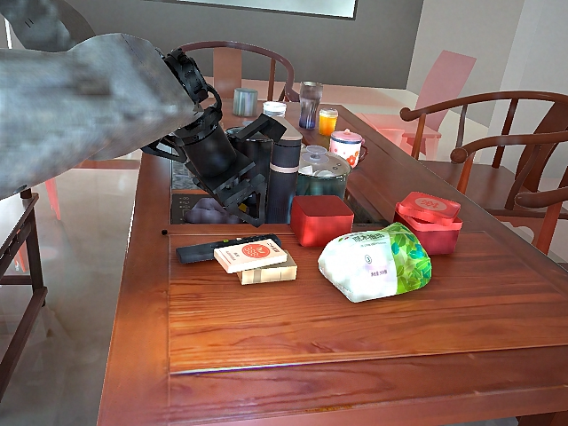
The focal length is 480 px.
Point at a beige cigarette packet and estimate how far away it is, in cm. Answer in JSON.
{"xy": [279, 270], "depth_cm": 73.4}
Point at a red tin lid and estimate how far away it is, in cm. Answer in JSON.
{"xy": [409, 206], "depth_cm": 85.7}
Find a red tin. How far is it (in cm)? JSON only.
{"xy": [325, 227], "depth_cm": 84.1}
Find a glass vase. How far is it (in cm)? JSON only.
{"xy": [307, 114], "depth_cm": 158.8}
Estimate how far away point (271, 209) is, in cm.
95.6
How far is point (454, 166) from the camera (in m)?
2.216
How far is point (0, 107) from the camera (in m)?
0.298
